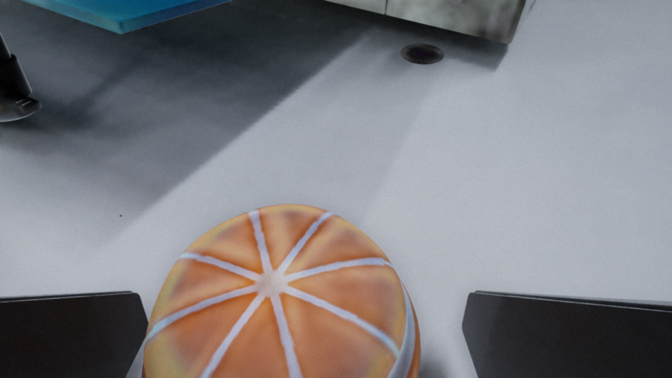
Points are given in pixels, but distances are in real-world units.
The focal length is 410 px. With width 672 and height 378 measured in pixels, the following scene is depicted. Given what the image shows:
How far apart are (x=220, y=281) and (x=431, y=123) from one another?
126mm

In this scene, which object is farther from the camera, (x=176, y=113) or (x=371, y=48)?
(x=371, y=48)

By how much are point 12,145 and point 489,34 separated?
217mm

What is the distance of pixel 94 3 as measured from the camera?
0.100 metres

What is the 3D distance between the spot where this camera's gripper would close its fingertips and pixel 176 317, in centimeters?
3.0

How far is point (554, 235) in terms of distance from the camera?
0.135 m

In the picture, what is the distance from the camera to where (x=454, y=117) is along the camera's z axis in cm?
18.0

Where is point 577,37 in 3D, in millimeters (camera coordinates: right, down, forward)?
(140, -88, 237)

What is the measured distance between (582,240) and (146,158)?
0.160m

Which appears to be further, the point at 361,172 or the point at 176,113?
the point at 176,113

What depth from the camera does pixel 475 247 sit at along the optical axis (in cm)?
13.2

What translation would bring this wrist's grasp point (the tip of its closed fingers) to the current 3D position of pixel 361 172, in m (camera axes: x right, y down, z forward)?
(0.017, -0.034, 0.061)

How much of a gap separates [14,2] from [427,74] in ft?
0.877

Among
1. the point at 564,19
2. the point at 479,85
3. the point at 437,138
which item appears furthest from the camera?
the point at 564,19

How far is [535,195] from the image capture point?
0.485 ft

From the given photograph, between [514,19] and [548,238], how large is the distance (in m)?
0.112

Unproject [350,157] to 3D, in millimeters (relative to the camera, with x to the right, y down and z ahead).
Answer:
(6, -12, 161)

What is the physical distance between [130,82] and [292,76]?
7.8cm

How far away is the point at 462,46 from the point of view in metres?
0.227

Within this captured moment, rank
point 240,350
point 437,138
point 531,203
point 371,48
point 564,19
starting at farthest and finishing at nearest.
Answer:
1. point 564,19
2. point 371,48
3. point 437,138
4. point 531,203
5. point 240,350

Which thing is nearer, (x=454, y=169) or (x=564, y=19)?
(x=454, y=169)

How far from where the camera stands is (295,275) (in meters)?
0.079

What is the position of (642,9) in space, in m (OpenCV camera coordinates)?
(0.199, -0.116, 0.265)

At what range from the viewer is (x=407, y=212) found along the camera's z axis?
142 millimetres

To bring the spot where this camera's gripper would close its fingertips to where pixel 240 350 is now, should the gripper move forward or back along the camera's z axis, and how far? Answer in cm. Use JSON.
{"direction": "back", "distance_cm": 2.7}

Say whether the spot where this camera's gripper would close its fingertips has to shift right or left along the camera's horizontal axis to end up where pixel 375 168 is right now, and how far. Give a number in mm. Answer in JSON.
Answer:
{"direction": "right", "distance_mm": 22}

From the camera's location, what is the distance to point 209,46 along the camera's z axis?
225 millimetres
